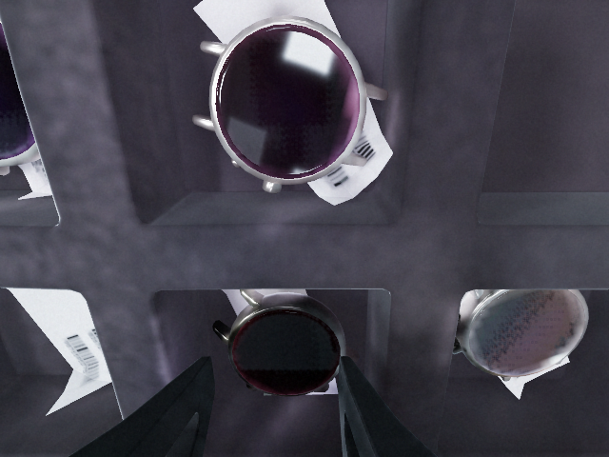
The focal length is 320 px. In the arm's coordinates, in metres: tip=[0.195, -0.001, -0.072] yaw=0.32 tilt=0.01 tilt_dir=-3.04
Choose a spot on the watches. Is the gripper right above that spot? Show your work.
Watches: at (298, 100)
Where the gripper would land: (278, 353)
Offset right in the image: about 0.007 m
Offset up in the image: about 0.078 m
Image right, in the arm's axes = (cos(yaw), sin(yaw)) = (cos(0.32), sin(0.32)) = (0.949, 0.315)
Image up, in the arm's axes = (-sin(yaw), cos(yaw)) = (-0.315, 0.949)
Move = offset right * image right + offset up * image up = 0.007 * (0.949, 0.315) + 0.078 * (-0.315, 0.949) = (-0.018, 0.076) m
Goal = tip + move = (0.195, -0.001) + (-0.018, 0.076) = (0.177, 0.075) m
Distance to move = sqrt((-0.018)^2 + 0.076^2) = 0.078 m
Lined up (within 0.02 m)? 0.078 >= 0.02, so no
